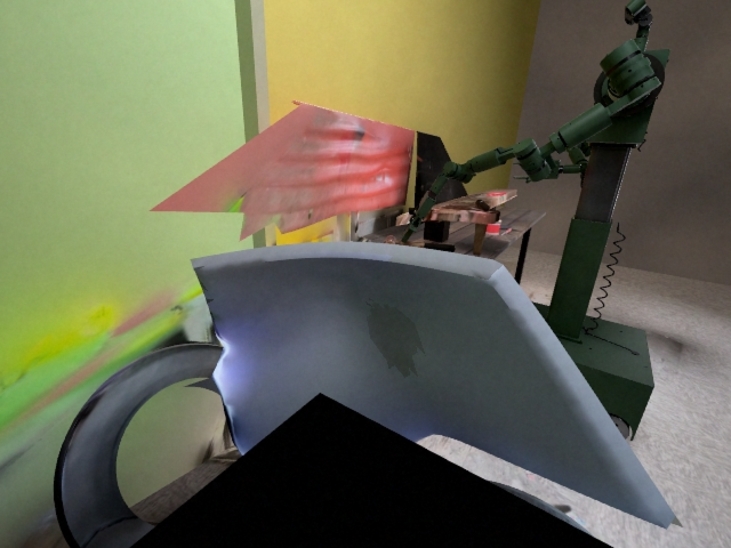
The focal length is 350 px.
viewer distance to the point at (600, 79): 120.0 cm.
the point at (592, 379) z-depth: 139.9 cm.
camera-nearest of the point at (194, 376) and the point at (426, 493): The point at (426, 493).
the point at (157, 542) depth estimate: 48.4 cm.
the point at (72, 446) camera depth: 80.2 cm.
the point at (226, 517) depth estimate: 52.0 cm.
